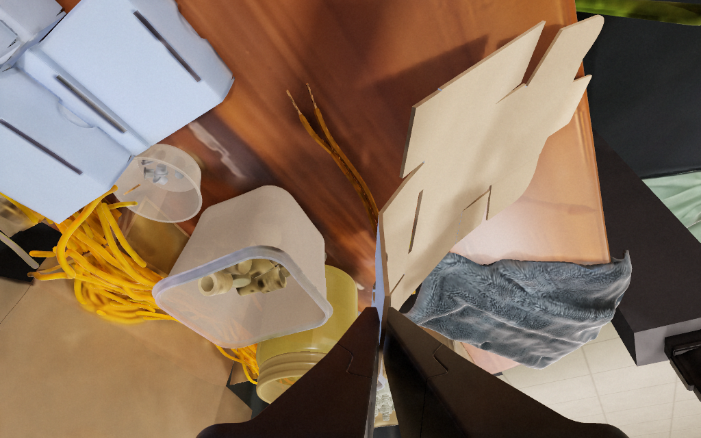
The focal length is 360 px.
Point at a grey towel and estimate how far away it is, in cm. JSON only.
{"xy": [497, 295], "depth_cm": 38.3}
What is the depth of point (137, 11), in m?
0.18
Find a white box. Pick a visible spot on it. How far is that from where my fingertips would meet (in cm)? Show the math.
Where the fingertips would meet: pixel (380, 315), depth ≈ 13.0 cm
White box: pixel (123, 46), depth ≈ 19.1 cm
Ahead = object depth − fingertip depth = 19.1 − 13.0 = 6.1 cm
Right of the fingertips ≈ -13.2 cm
Down from the fingertips ≈ -12.7 cm
Straight-line distance = √(ahead² + right² + down²) = √(6.1² + (-13.2)² + (-12.7)²) = 19.3 cm
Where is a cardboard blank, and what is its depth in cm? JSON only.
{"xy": [451, 123], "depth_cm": 14.0}
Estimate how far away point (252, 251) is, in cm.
23.9
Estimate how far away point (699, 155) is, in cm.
90.8
